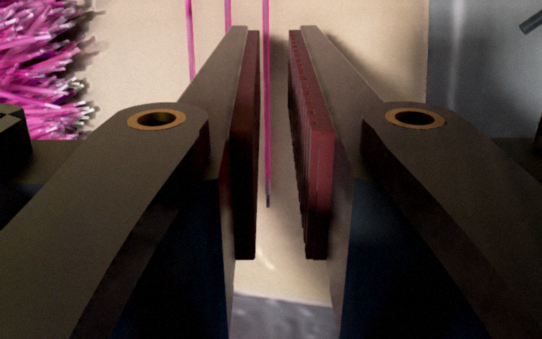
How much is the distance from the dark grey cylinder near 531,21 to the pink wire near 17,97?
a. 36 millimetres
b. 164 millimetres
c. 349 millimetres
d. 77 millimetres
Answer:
b
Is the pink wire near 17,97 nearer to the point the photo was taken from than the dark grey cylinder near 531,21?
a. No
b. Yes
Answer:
a
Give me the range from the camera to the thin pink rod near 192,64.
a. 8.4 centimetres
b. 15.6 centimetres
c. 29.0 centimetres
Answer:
b
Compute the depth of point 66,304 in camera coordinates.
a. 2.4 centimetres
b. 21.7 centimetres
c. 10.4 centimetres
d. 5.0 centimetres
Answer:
a
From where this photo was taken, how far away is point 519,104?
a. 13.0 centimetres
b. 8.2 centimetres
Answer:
a
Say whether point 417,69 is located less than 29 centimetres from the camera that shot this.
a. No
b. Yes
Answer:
b
